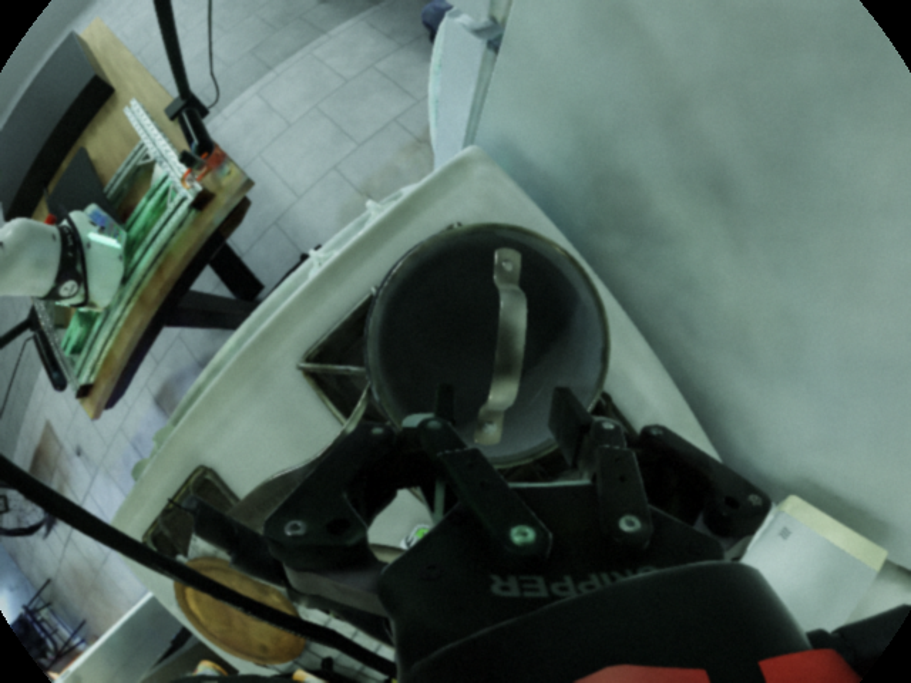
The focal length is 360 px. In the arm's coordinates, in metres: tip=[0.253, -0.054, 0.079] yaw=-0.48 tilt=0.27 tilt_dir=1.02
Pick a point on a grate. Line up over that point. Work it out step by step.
Grate: pixel (349, 370)
Where the gripper would land: (482, 386)
Error right in the image ≈ -0.104 m
Error up in the image ≈ -0.004 m
Image right, in the arm's axes = (cos(yaw), sin(yaw)) = (cos(-0.48), sin(-0.48)) = (0.887, -0.462)
Image up, in the arm's axes = (-sin(yaw), cos(yaw)) = (0.462, 0.887)
Move = error right × image right + error up × image up = -0.104 × (0.887, -0.462) + (-0.004) × (0.462, 0.887) = (-0.094, 0.044) m
New position = tip + move = (0.253, -0.054) + (-0.094, 0.044) = (0.159, -0.010) m
Length of the move = √((-0.094)² + 0.044²) = 0.104 m
Lined up already (within 0.02 m)? 0.104 ≥ 0.02, so no
